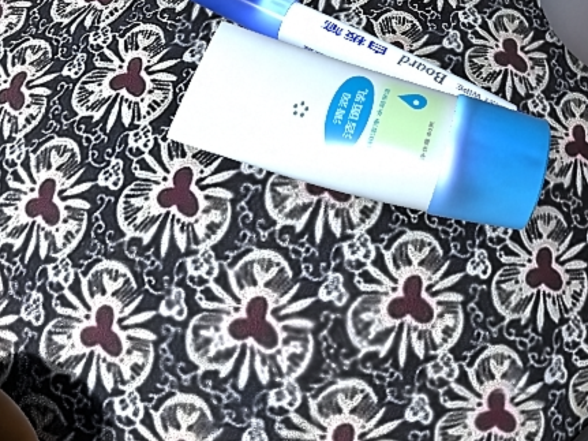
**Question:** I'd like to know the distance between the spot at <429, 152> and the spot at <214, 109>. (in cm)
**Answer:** approx. 7.0 cm

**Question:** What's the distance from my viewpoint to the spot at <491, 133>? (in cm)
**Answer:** approx. 13.3 cm

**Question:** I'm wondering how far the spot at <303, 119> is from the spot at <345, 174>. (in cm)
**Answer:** approx. 2.1 cm

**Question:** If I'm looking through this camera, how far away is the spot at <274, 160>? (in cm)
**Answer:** approx. 15.0 cm

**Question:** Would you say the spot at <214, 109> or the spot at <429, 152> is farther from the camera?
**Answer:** the spot at <214, 109>

